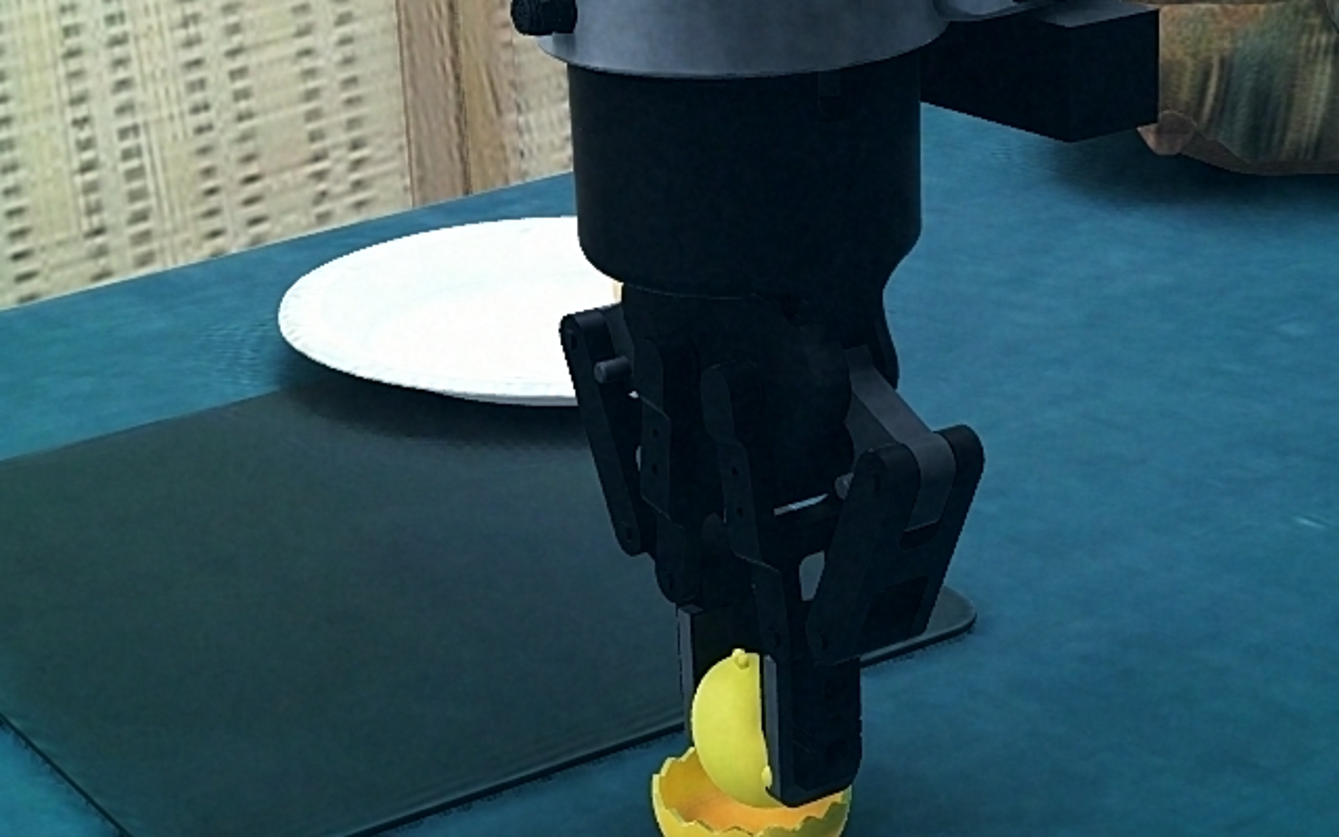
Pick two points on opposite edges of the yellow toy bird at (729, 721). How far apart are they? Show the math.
True size ≈ 3.3 cm
Edge pixels: (720, 661), (743, 803)
Apparent size = √((743 - 720)² + (803 - 661)²) = 144 px
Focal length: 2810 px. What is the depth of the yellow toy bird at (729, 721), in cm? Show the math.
Depth = focal length · true size / apparent size = 2810 · 3.3 / 144 = 64.4 cm
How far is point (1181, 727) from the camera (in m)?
0.714
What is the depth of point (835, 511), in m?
0.618
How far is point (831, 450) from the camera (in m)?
0.603
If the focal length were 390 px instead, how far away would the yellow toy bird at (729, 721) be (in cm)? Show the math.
Depth = focal length · true size / apparent size = 390 · 3.3 / 144 = 8.9 cm
